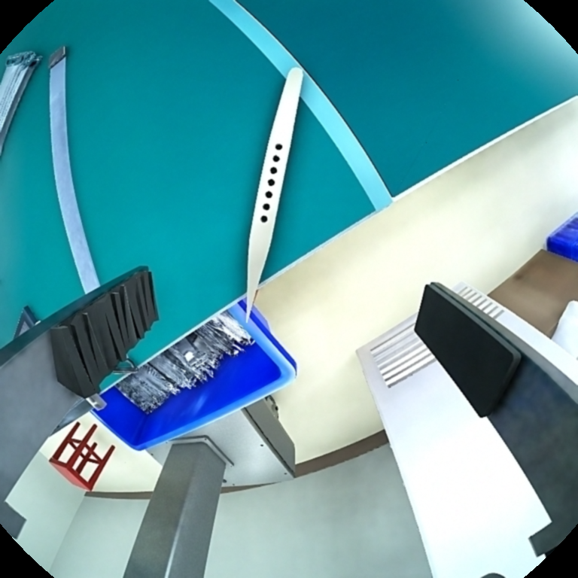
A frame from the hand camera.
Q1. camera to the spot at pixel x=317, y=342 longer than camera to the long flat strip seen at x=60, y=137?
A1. yes

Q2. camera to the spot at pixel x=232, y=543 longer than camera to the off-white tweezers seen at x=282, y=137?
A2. yes

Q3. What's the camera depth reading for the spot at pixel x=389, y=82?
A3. 3.6 inches

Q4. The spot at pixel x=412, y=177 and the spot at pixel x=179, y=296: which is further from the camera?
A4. the spot at pixel x=179, y=296

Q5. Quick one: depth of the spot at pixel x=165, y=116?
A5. 3.9 inches

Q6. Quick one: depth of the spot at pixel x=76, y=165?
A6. 4.1 inches

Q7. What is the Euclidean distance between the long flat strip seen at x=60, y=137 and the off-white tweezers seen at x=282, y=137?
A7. 5.7 inches

